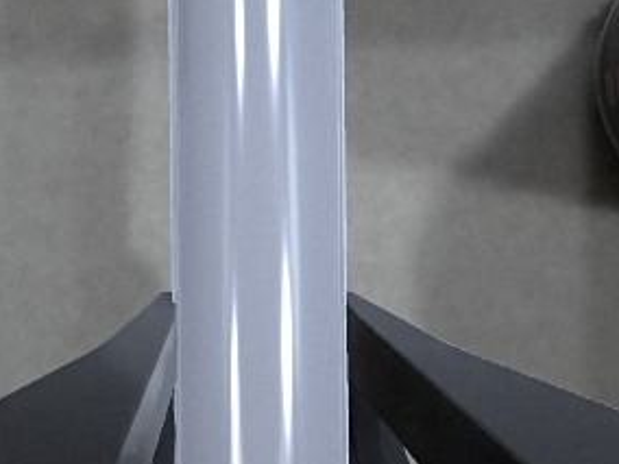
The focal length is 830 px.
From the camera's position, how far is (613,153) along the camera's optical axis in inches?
7.48

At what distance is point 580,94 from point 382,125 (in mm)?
44

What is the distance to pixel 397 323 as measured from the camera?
0.104 metres

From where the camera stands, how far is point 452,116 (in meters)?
0.186

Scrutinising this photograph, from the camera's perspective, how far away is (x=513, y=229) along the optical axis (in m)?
0.186

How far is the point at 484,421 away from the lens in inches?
2.75

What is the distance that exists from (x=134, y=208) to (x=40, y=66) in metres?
0.038

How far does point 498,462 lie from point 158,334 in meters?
0.043

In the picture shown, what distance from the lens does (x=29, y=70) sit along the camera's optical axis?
0.174 meters

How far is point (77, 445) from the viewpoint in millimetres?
61

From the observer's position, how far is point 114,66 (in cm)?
17.7

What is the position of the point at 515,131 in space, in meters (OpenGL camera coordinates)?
(0.044, 0.022, -0.187)

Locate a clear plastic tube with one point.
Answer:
(258, 423)

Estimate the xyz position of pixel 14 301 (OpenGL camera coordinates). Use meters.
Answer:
(-0.063, -0.015, -0.172)

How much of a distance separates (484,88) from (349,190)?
0.038 m
